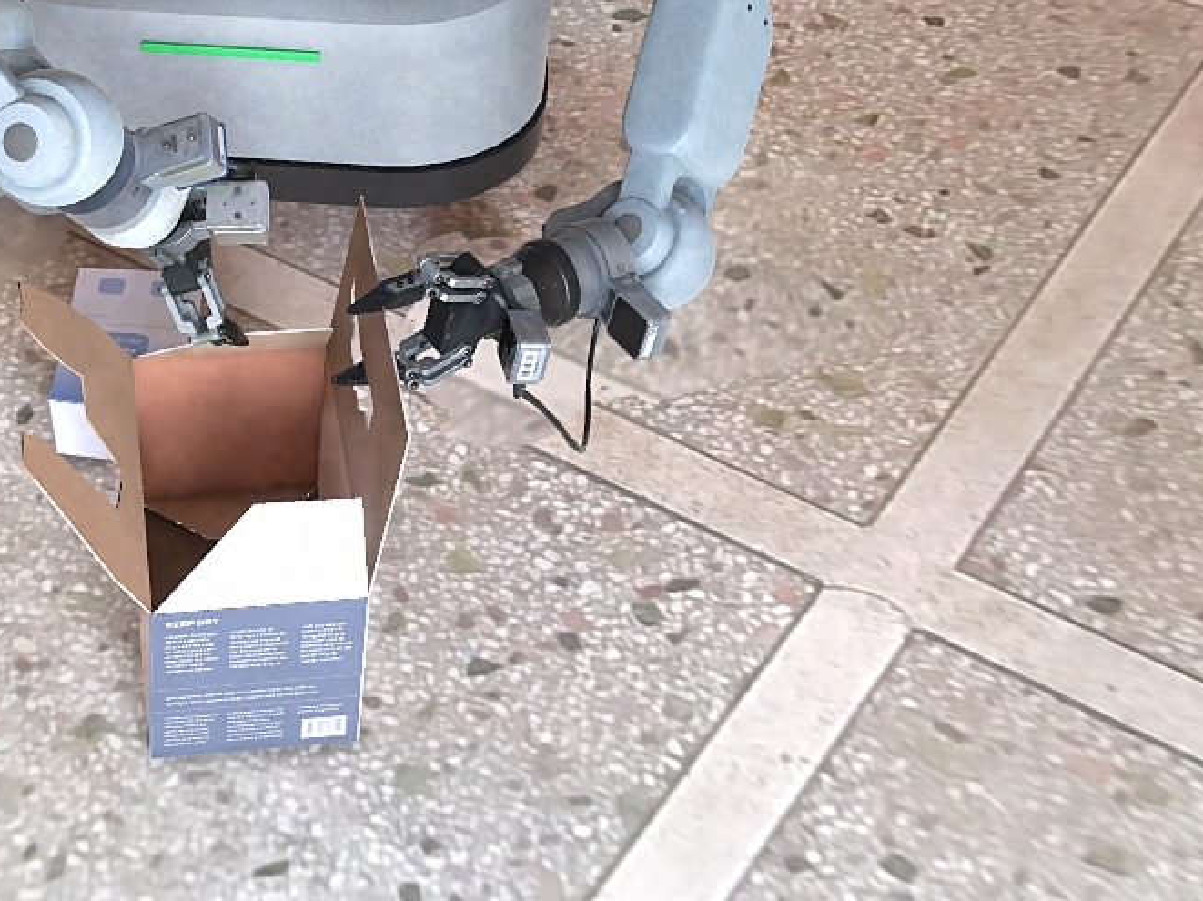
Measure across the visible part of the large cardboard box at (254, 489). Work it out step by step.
Real size ≈ 23.7 cm
Edge pixels: (71, 526), (405, 459)
Size in the image = sqrt((405 - 71)^2 + (526 - 459)^2) = 341 px
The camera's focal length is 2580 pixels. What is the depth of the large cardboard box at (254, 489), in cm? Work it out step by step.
Depth = focal length * real size / size in the image = 2580 * 23.7 / 341 = 179.3 cm
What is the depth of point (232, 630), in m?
1.85
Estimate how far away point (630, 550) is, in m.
2.11
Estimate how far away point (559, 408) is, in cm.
224.4
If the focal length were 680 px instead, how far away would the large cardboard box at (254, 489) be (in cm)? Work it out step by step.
Depth = focal length * real size / size in the image = 680 * 23.7 / 341 = 47.3 cm
